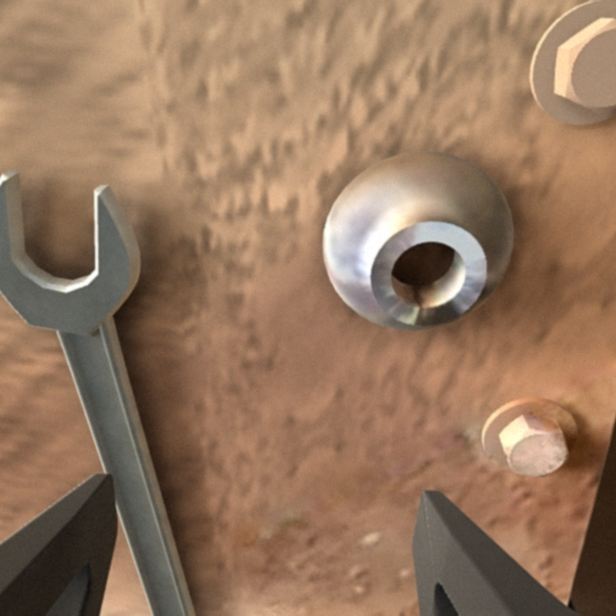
Question: What's the tool-frame vertical offset between the gripper's line and the domed metal ring? Measure in mm. Digits only. Use signs: + is up.
Answer: +45

Question: Current distance from fingertips to the silver open end wrench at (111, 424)? Measure in mm. Digits only.
Answer: 74

Question: How far must the jaws travel forward to reach the level of the domed metal ring? Measure in mm. Digits only.
Answer: 41

Question: How big is the sideways gap from the hand to the surface at (367, 160), and which way? Measure in mm. Digits only. Positive means right.
Answer: +21

Question: How far above or below the gripper's pointing line is the surface at (367, 160) in the wrist camera image? Measure in mm. Digits only. Count up as positive.
Answer: +50

Question: What side-to-side motion aligns the claw with the domed metal ring? Measure in mm. Digits only. Count right as positive.
Answer: +28

Question: How much more must the gripper move forward for its fingers to be level with the surface at (367, 160)? Measure in mm. Digits only.
Answer: 57

